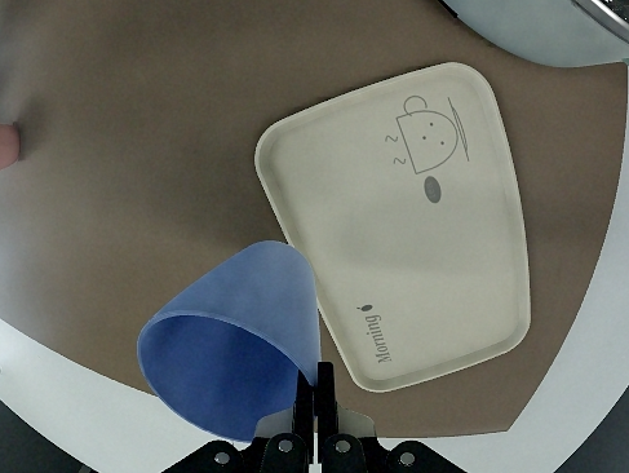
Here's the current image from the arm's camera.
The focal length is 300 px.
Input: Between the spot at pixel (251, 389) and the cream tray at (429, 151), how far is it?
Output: 0.222 meters
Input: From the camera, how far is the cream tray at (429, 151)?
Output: 0.231 meters
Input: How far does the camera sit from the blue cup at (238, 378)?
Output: 0.157 meters
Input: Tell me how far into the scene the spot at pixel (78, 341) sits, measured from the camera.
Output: 0.378 meters
